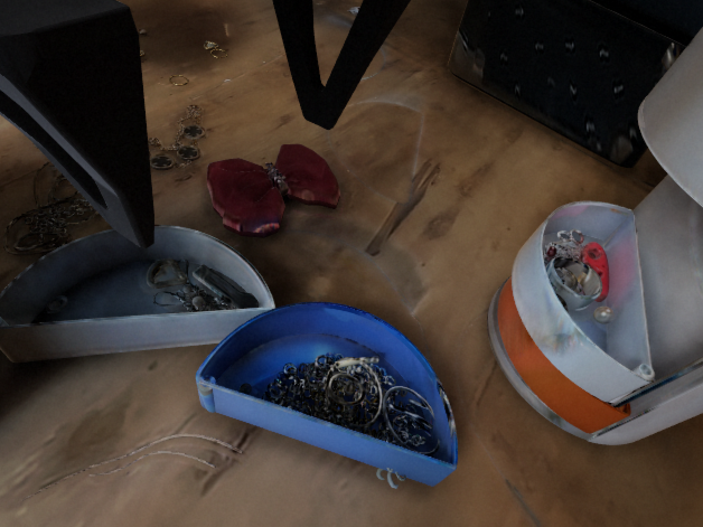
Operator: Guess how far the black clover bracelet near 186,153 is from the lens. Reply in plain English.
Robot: I'd estimate 25.6 centimeters.
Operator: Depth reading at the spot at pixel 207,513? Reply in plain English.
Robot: 15.2 centimeters.
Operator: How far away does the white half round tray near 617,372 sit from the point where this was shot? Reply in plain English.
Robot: 15.4 centimeters.
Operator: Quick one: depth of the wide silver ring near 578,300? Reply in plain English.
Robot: 18.4 centimeters, roughly.
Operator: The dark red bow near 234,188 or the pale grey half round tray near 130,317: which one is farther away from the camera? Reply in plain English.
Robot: Looks like the dark red bow.
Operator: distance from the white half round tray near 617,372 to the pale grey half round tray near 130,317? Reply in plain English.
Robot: Around 18.2 centimeters.
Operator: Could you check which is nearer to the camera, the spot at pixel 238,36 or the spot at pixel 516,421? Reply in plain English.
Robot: The spot at pixel 516,421, I think.
